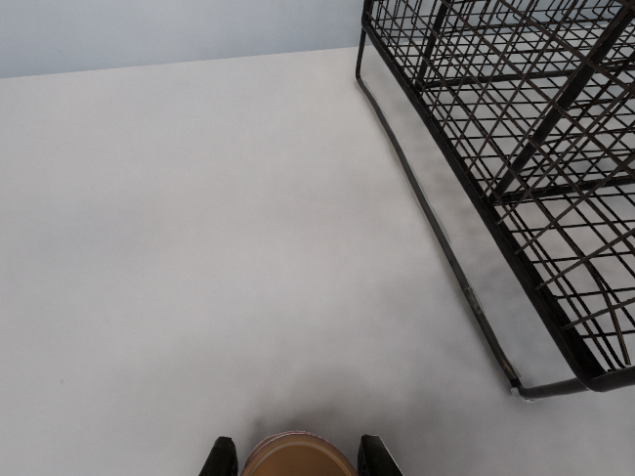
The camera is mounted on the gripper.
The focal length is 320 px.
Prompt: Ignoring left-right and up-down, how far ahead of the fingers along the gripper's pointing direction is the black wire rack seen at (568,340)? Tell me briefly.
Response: Something like 0.8 centimeters.

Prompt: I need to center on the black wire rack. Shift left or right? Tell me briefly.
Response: Easy: right.

